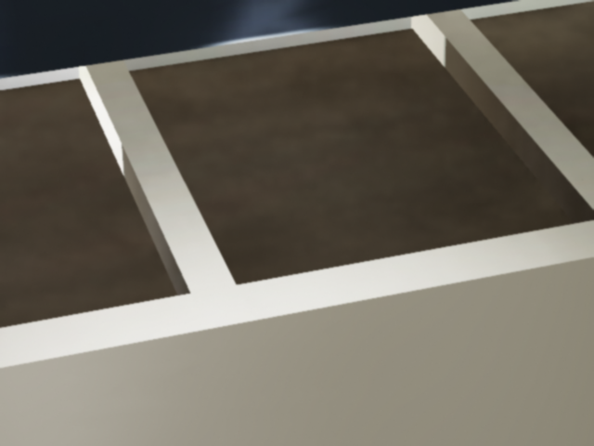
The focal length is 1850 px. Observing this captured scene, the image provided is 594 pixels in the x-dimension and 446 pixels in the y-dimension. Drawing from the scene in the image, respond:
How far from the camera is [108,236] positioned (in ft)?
5.668

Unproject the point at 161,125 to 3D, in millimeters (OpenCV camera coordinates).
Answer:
(-140, -100, 1909)

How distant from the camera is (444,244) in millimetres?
1706

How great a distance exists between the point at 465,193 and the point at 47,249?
1.324 ft

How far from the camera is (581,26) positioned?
2092 mm

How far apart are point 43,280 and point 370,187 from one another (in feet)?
1.112

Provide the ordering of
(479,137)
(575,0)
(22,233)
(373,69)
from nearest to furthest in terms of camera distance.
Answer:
1. (22,233)
2. (479,137)
3. (373,69)
4. (575,0)

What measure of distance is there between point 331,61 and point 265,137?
0.183m

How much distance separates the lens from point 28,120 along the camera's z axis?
6.310 feet

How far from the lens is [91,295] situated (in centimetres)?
164.5

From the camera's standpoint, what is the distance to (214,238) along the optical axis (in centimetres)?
172.2

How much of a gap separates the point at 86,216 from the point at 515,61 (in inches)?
21.18

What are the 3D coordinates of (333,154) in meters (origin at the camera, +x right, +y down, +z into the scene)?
(0.037, -0.068, 1.852)

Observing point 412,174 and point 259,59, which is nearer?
point 412,174

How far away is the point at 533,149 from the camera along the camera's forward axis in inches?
75.32

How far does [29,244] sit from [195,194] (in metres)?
0.174

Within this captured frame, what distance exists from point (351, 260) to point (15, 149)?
0.398 meters

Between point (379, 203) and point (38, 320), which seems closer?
point (38, 320)

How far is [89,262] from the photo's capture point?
169.0 centimetres

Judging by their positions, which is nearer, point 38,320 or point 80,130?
point 38,320

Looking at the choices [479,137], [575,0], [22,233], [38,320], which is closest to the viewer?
[38,320]

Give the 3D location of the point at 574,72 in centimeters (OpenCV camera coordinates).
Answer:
(30.0, -16.3, 199.7)

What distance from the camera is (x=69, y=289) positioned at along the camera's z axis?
1653mm
